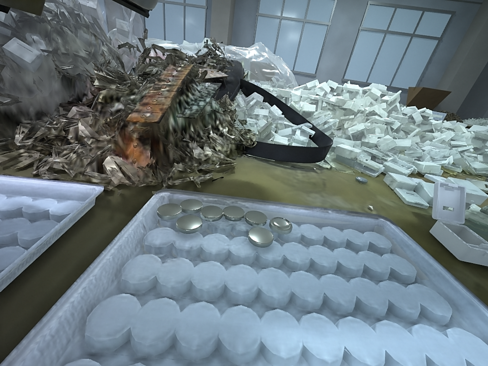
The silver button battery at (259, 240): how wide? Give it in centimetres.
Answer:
1.1 cm
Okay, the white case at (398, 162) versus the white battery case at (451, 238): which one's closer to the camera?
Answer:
the white battery case
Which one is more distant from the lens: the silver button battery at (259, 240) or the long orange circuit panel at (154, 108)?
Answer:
the long orange circuit panel
